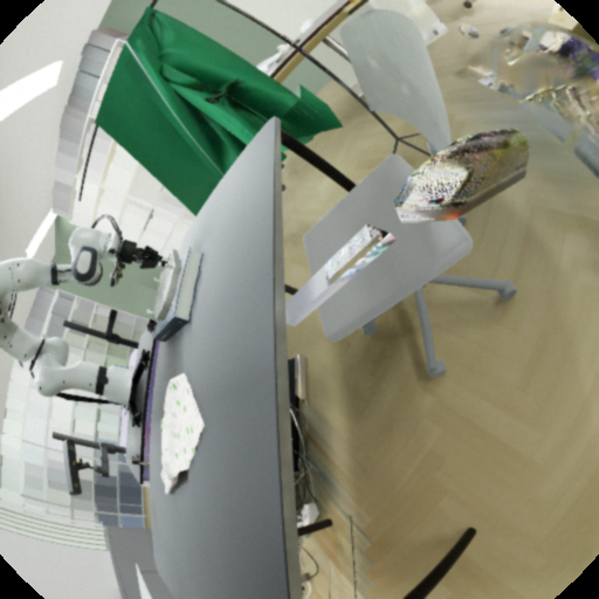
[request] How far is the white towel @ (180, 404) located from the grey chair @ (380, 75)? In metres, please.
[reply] approx. 0.847 m
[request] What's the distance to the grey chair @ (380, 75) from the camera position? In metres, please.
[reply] approx. 0.436 m
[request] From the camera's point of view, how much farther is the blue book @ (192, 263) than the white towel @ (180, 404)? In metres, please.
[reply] approx. 0.163 m
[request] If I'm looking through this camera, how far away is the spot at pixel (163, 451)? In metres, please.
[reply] approx. 0.481 m
